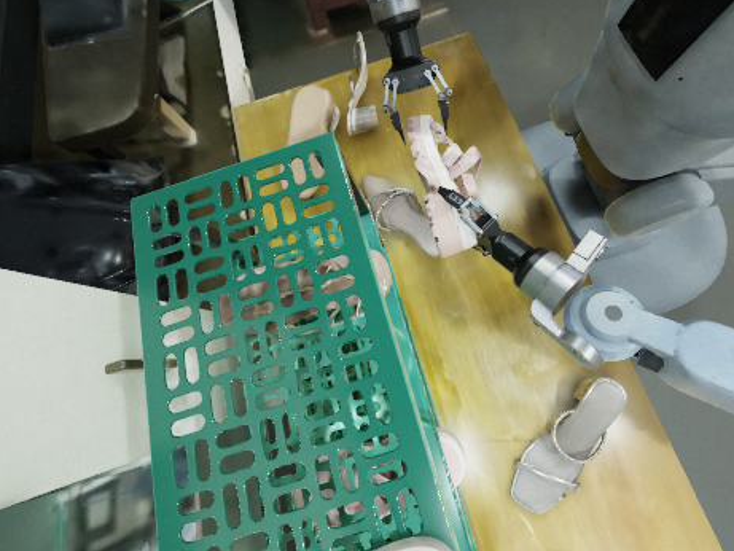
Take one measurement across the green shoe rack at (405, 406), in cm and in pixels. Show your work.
Real size ≈ 31.7 cm
Edges: (154, 510), (439, 426)
Apparent size = √((439 - 154)² + (510 - 426)²) = 297 px
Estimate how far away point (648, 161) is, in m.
0.479
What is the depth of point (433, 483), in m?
0.313
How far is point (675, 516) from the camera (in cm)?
63.9
